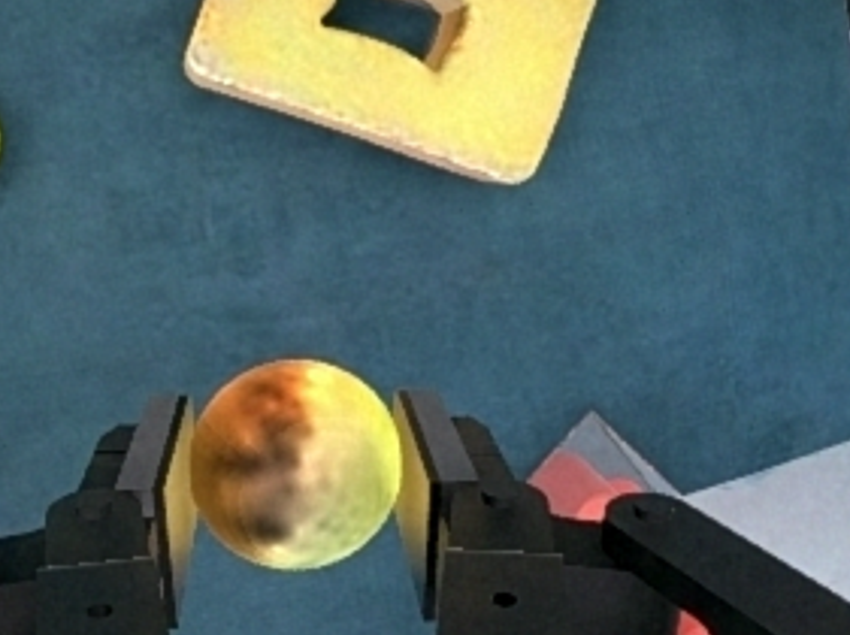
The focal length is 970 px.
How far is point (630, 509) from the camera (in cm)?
11.3
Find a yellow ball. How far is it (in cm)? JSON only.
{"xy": [291, 497], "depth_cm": 14.0}
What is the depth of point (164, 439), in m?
0.137
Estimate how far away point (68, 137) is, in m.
0.290
